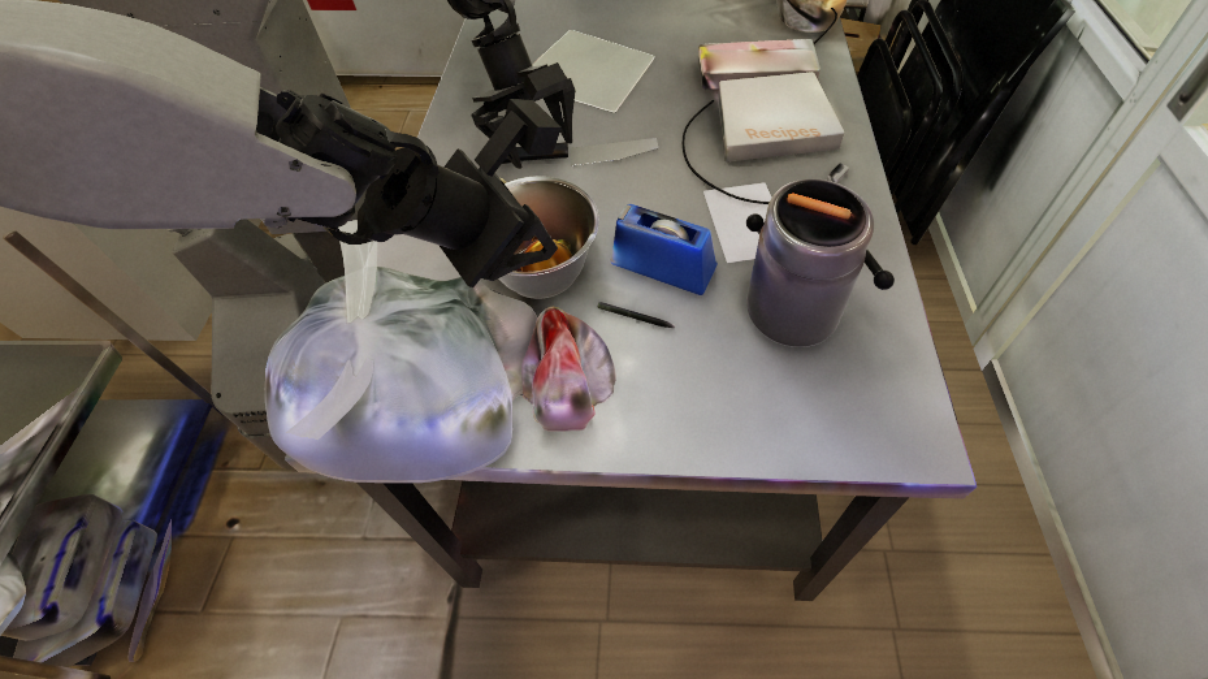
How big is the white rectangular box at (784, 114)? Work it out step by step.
True span ≈ 20.1 cm
Edge pixels: (720, 122), (833, 109)
Span in pixels = √((833 - 720)² + (122 - 109)²) = 114 px
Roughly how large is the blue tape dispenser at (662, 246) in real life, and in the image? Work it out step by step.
True span ≈ 15.7 cm
Edge pixels: (615, 230), (716, 266)
Span in pixels = √((716 - 615)² + (266 - 230)²) = 107 px
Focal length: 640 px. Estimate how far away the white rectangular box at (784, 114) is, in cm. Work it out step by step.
Distance = focal length · true span / span in pixels = 640 · 20.1 / 114 = 112.8 cm
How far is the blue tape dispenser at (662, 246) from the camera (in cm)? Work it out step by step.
Distance = focal length · true span / span in pixels = 640 · 15.7 / 107 = 93.9 cm
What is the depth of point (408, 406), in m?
0.655
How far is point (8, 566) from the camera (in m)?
1.113
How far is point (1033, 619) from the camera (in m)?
1.350
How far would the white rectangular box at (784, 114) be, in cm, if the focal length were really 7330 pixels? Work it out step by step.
Distance = focal length · true span / span in pixels = 7330 · 20.1 / 114 = 1292.4 cm
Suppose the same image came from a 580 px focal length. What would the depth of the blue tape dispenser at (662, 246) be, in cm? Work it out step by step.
Distance = focal length · true span / span in pixels = 580 · 15.7 / 107 = 85.1 cm
